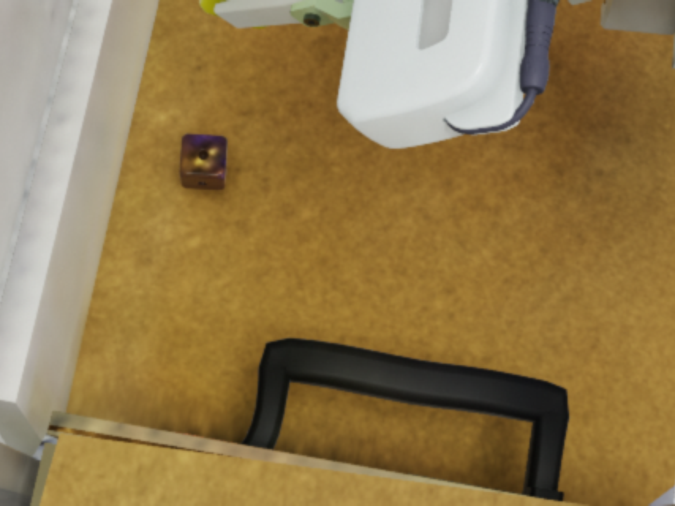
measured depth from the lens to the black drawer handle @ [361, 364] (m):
0.771
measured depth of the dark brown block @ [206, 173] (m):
0.920
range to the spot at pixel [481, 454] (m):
0.920
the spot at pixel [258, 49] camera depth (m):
0.991
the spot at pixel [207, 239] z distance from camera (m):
0.945
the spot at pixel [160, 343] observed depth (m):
0.920
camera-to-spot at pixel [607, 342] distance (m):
0.952
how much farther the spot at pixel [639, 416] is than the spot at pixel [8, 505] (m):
0.276
